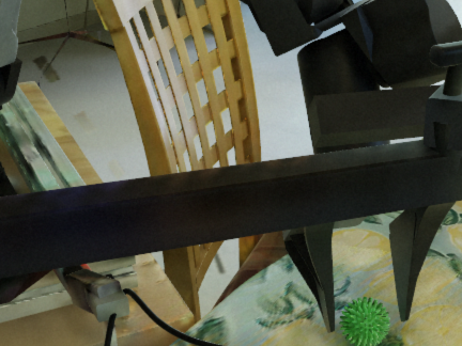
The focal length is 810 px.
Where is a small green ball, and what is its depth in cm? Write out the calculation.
Position in the image: (373, 316)
Edge pixels: (341, 318), (388, 326)
Span in the image = sqrt((388 - 341)^2 + (326 - 318)^2) = 48 px
Physical span ≈ 3.7 cm
Depth = focal length * physical span / span in the image = 810 * 3.7 / 48 = 62.4 cm
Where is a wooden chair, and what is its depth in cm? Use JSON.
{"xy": [226, 26], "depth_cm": 126.0}
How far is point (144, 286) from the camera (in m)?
0.68
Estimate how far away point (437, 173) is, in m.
0.38
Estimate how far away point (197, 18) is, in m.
1.17
